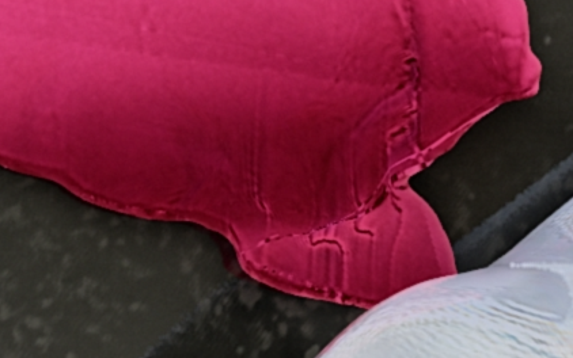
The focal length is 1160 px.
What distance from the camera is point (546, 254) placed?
0.394 meters

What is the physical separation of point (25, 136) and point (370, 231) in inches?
4.82

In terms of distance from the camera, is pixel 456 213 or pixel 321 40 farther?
pixel 456 213

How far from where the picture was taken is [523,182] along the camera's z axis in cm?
44.0

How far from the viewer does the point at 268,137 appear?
401mm

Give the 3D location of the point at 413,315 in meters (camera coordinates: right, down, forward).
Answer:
(0.033, 0.036, 0.320)

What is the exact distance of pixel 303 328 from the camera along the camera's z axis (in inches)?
16.37

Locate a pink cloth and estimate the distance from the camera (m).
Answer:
(216, 102), 0.399 m

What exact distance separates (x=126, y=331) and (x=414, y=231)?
106 mm

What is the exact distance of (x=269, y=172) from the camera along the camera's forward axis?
40.0cm

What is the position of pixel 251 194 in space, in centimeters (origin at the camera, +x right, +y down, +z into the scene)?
(-1.2, 0.5, 39.9)

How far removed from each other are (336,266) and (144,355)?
0.073 m

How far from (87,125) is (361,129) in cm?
9.4

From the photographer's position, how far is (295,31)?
0.405m

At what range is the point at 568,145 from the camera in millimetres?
445

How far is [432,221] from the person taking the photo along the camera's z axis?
1.369ft
